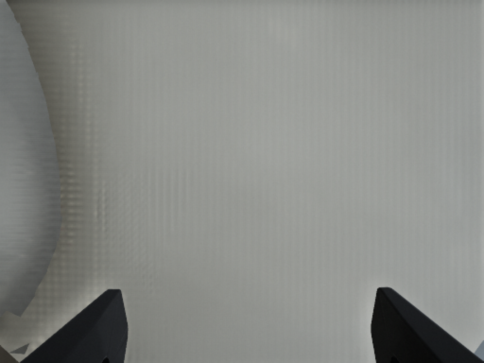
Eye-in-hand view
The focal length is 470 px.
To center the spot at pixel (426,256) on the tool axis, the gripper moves 0.08m right and 0.05m down.
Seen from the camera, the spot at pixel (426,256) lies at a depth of 0.20m.
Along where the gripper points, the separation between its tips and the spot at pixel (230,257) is 0.06m.
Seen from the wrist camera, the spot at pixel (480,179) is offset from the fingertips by 0.11m right.
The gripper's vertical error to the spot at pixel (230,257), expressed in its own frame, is 0.03m down.
